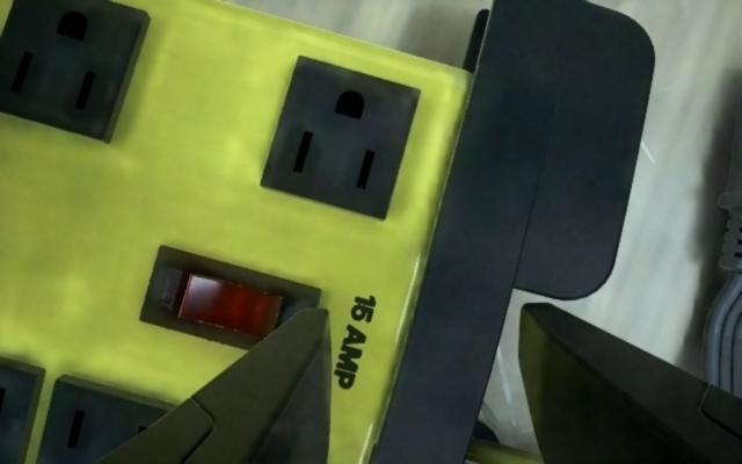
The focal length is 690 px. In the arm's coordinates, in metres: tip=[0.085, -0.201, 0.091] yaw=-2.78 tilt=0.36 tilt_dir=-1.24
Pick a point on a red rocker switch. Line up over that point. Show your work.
Red rocker switch: at (225, 310)
Where the gripper would land: (413, 318)
Error right in the image ≈ -0.037 m
Error up in the image ≈ 0.002 m
Image right, in the arm's axes = (cos(yaw), sin(yaw)) = (cos(-2.78), sin(-2.78)) = (-0.935, -0.354)
Image up, in the arm's axes = (-sin(yaw), cos(yaw)) = (0.354, -0.935)
Move = error right * image right + error up * image up = -0.037 * (-0.935, -0.354) + 0.002 * (0.354, -0.935) = (0.035, 0.011) m
New position = tip + move = (0.085, -0.201) + (0.035, 0.011) = (0.120, -0.190) m
Length of the move = sqrt(0.035^2 + 0.011^2) = 0.037 m
Lined up before moving (within 0.02 m)? 0.037 >= 0.02, so no
